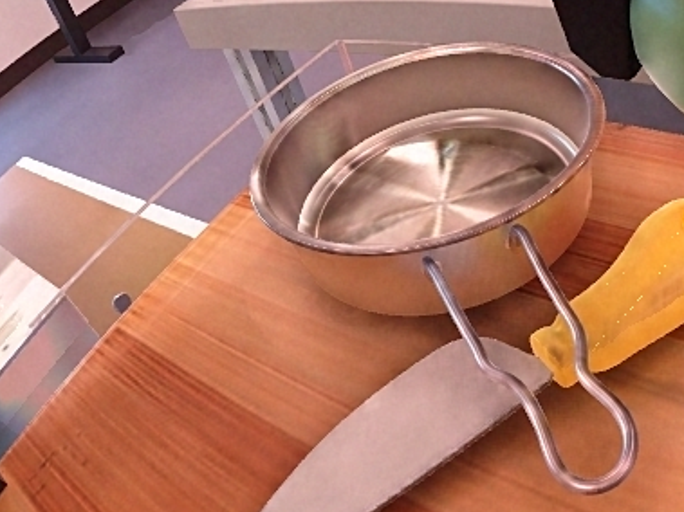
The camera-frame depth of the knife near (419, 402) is 13.2 cm.
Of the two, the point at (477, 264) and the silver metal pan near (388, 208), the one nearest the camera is the point at (477, 264).
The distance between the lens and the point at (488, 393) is 12.7 cm.
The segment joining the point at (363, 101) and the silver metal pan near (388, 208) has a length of 4.1 cm.
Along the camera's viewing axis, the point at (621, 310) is 12.0 cm out.
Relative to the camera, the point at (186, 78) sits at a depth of 177.5 cm.
